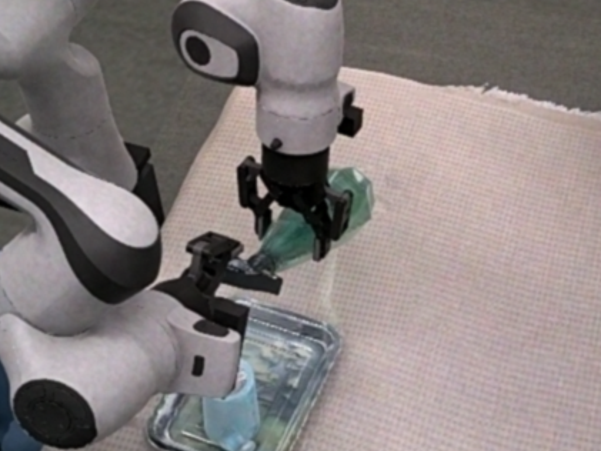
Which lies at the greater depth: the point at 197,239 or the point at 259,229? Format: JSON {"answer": "point at 259,229"}
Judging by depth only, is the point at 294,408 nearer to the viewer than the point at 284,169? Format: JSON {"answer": false}
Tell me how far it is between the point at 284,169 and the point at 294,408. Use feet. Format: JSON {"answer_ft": 1.2}
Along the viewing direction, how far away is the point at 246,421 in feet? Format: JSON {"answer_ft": 4.2}
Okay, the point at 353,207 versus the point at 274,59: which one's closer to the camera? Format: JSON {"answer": "point at 274,59"}
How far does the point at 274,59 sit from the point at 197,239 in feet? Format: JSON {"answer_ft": 0.6}
